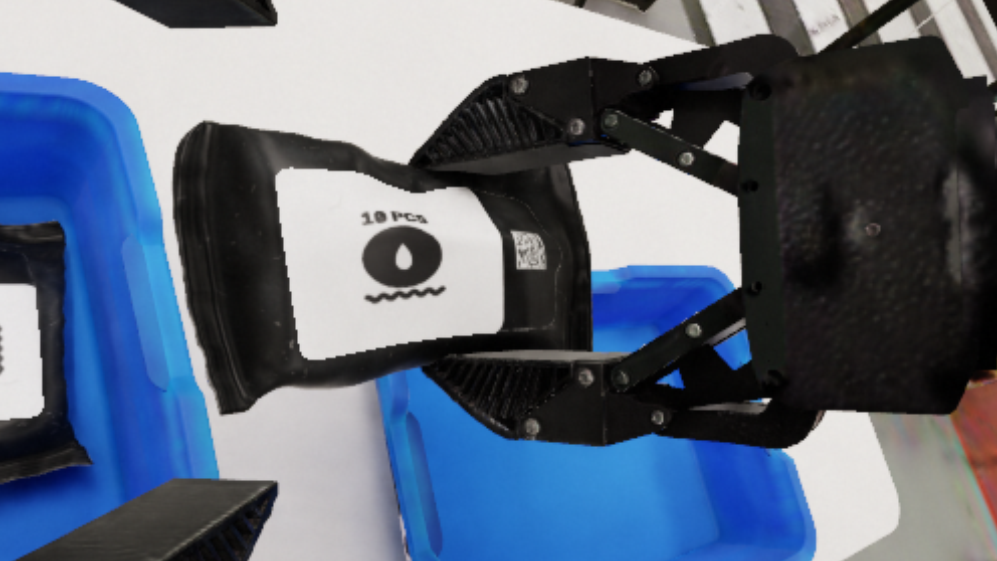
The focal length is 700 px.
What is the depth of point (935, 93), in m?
0.143
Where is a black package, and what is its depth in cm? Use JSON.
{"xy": [358, 260], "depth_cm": 20.1}
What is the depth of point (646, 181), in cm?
69.3
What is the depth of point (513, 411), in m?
0.216
